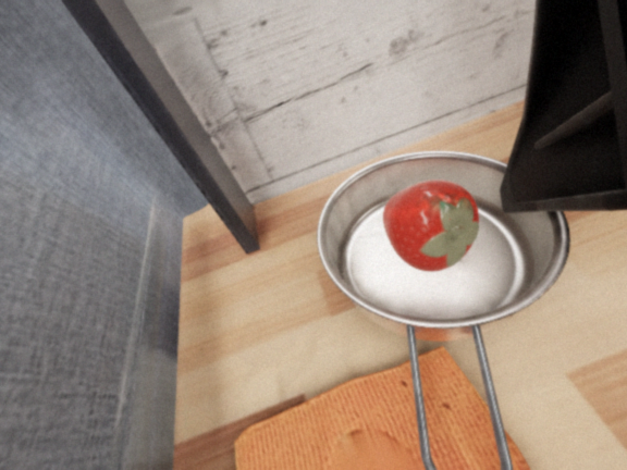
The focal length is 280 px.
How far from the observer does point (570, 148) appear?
3.26 inches

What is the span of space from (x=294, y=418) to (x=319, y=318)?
1.89 inches

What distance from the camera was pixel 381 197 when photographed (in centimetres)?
16.4

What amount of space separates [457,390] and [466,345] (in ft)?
0.076

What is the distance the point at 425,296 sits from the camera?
4.86 inches

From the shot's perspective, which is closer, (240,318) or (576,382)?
(576,382)

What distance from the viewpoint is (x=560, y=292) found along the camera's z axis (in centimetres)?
12.8

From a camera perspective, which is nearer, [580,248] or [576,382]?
[576,382]

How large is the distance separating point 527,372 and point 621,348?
3.9 cm

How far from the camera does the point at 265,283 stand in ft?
0.575

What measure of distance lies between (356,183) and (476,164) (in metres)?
0.060

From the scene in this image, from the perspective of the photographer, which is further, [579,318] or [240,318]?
[240,318]

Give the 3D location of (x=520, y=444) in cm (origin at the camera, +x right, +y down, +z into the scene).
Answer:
(7.9, 8.0, 10.2)

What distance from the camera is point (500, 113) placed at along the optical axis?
0.212 metres

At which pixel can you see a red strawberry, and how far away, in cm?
[443, 232], 10.6 cm

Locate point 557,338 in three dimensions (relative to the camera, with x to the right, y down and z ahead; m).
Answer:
(0.109, 0.046, 0.117)

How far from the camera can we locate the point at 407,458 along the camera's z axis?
0.335 ft

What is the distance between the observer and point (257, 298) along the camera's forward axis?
170 mm
